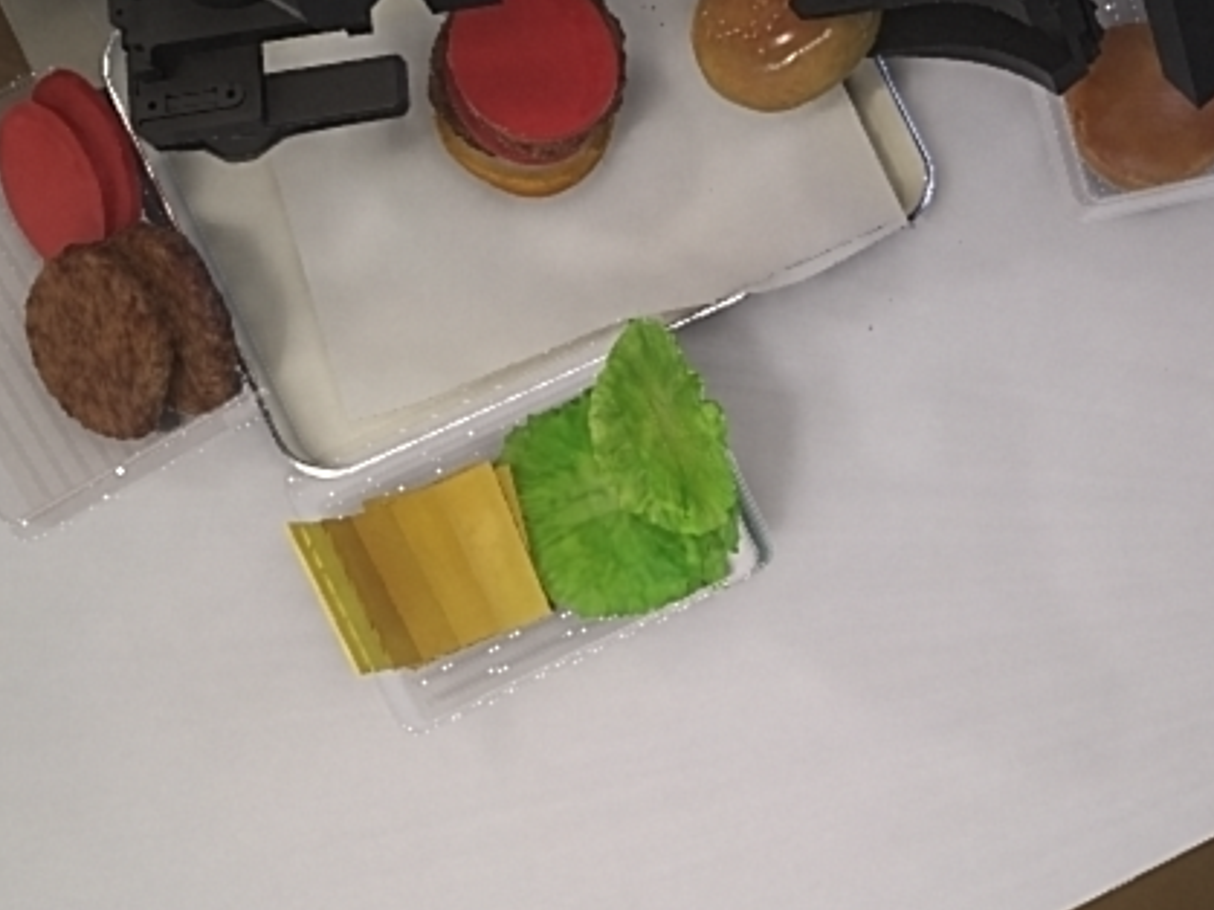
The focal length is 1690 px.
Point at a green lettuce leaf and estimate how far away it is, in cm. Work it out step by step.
Pixel: (627, 427)
Edge pixels: (607, 356), (715, 528)
Span in pixels = √((715 − 607)² + (528 − 356)²) = 203 px
Physical span ≈ 10.1 cm
Depth = focal length × physical span / span in pixels = 1690 × 10.1 / 203 = 84.1 cm
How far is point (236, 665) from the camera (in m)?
0.853
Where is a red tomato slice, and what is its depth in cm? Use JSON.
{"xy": [70, 186], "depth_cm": 81.5}
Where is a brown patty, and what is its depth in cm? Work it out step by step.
Pixel: (88, 360)
Edge pixels: (98, 241), (98, 433)
Span in pixels = 433 − 241 = 192 px
Physical span ≈ 9.5 cm
Depth = focal length × physical span / span in pixels = 1690 × 9.5 / 192 = 83.6 cm
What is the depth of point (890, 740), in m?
0.889
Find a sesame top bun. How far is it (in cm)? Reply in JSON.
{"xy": [769, 59], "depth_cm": 77.3}
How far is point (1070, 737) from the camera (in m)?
0.901
